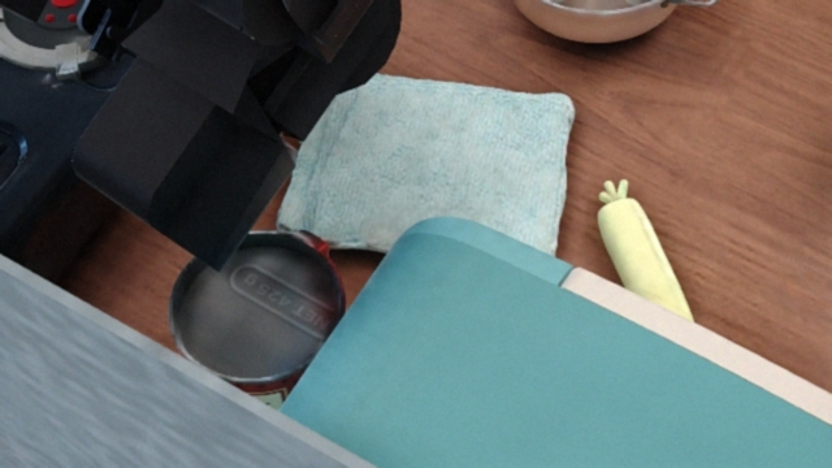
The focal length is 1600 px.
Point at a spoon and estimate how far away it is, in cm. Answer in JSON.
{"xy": [631, 232], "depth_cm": 68.1}
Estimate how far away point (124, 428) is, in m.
0.518
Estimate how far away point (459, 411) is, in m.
0.487
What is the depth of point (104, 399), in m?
0.506
